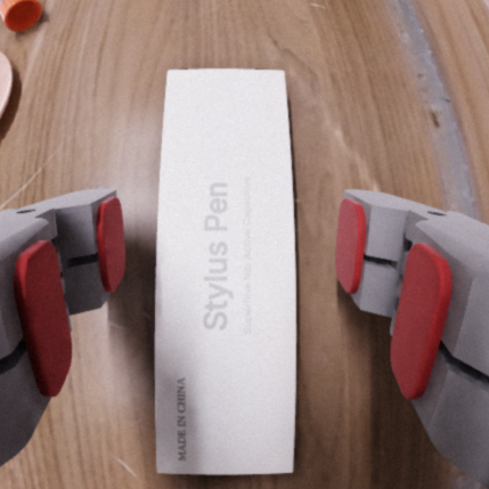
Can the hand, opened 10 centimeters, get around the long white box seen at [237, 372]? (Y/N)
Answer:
Y
